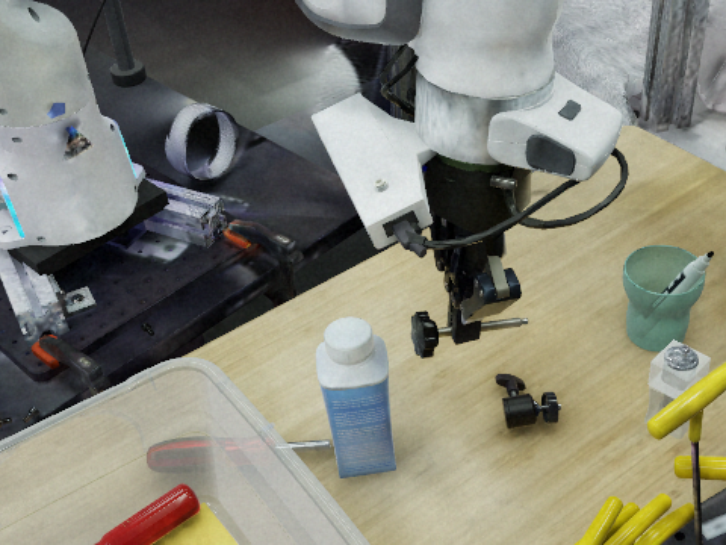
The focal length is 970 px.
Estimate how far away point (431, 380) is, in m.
0.938
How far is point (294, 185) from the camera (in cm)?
124.8
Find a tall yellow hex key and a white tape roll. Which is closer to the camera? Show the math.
Tall yellow hex key: pixel (719, 377), depth: about 60.9 cm
White tape roll: pixel (226, 130), depth: about 127.7 cm
Compare the depths: 60.9 < 127.7
Answer: tall yellow hex key
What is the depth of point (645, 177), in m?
1.174
